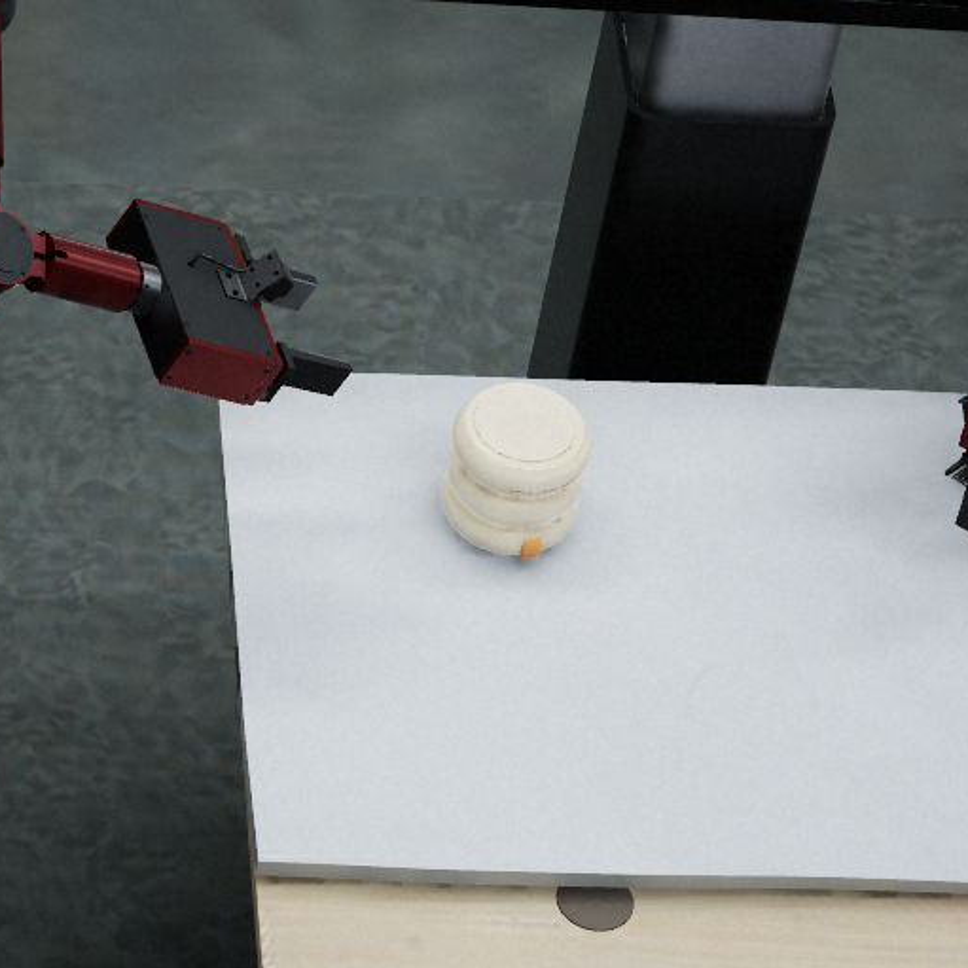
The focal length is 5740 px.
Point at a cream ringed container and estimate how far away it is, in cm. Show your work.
Position in the image: (508, 510)
Endpoints: (499, 552), (532, 384)
Apparent span = sqrt((532 - 499)**2 + (552 - 384)**2) = 171 px
Physical span ~ 12.9 cm
Distance = focal length * physical span / apparent span = 5740 * 12.9 / 171 = 433.0 cm
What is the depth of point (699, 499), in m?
4.384
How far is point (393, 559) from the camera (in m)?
4.300
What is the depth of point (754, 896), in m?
4.147
